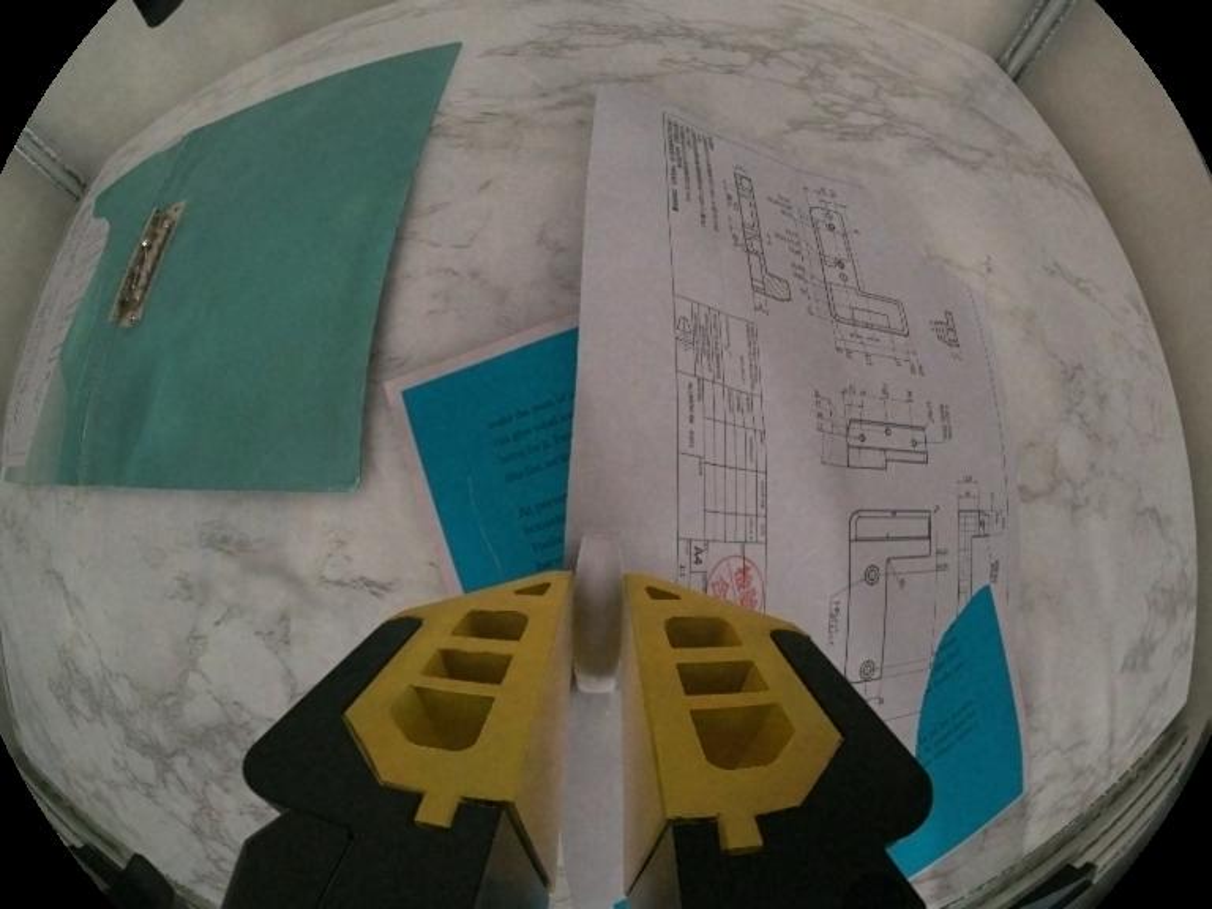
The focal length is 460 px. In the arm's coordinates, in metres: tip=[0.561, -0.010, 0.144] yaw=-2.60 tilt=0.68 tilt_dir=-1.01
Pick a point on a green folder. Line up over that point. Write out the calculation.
Green folder: pixel (216, 377)
Going straight down, the gripper lands at: (602, 571)
Offset right in the image ≈ -0.188 m
Offset up in the image ≈ 0.072 m
Image right, in the arm's axes = (cos(yaw), sin(yaw)) = (cos(-2.60), sin(-2.60)) = (-0.857, -0.516)
Image up, in the arm's axes = (-sin(yaw), cos(yaw)) = (0.516, -0.857)
Move = offset right × image right + offset up × image up = -0.188 × (-0.857, -0.516) + 0.072 × (0.516, -0.857) = (0.198, 0.035) m
Target = tip + move = (0.561, -0.010) + (0.198, 0.035) = (0.759, 0.025) m
Length of the move = √(0.198² + 0.035²) = 0.201 m
Lined up before moving (within 0.02 m)? 0.201 ≥ 0.02, so no
